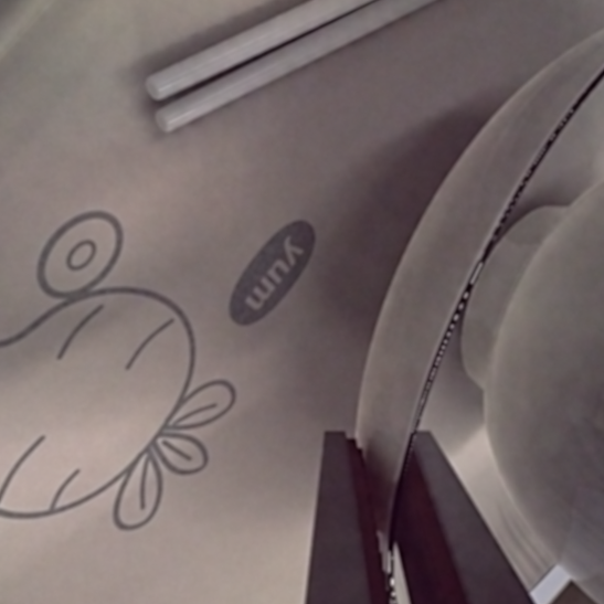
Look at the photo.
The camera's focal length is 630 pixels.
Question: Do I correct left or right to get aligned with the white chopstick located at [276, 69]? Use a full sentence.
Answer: For alignment with the white chopstick located at [276, 69], the direction of travel is left.

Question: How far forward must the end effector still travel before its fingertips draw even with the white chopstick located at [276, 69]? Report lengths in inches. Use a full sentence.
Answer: The forward offset of the white chopstick located at [276, 69] from the gripper's fingertips along the gripper's axis is 0.7 inches.

